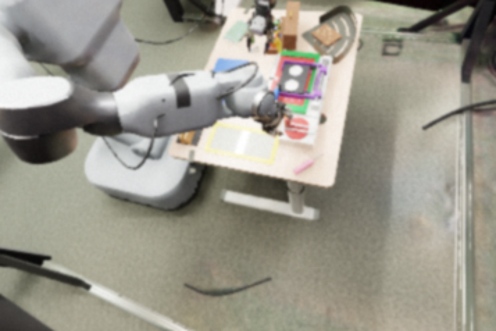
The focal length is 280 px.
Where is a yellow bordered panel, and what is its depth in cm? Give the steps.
Location: (243, 142)
Endpoints: (209, 136), (277, 149)
Apparent size = sqrt((277 - 209)^2 + (149 - 136)^2) = 69 px
Real size: about 25.7 cm
Distance = focal length * real size / apparent size = 280 * 25.7 / 69 = 104.3 cm
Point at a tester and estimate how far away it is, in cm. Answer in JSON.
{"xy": [293, 134], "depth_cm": 93.6}
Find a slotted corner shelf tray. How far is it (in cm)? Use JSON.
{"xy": [338, 13], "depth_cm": 121.7}
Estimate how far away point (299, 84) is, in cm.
98.9
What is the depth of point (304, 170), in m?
0.927
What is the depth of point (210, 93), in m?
0.507
